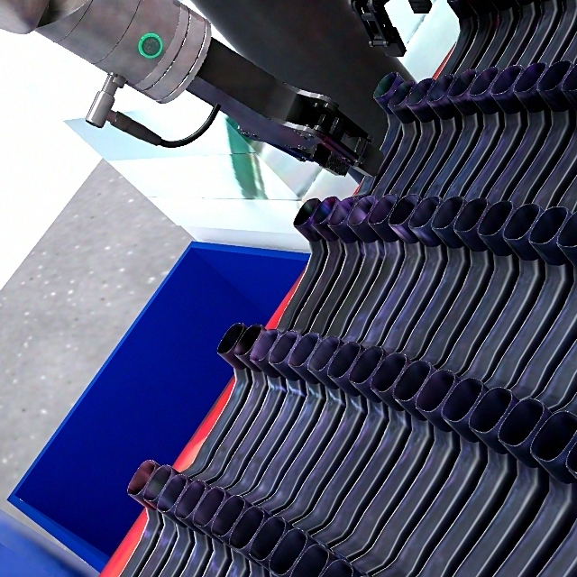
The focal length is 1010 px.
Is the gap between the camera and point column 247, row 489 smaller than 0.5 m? No.
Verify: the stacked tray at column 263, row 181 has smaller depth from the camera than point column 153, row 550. No.
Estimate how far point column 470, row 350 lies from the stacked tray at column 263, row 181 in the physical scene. 0.889 m.
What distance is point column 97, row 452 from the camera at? 1.898 m.
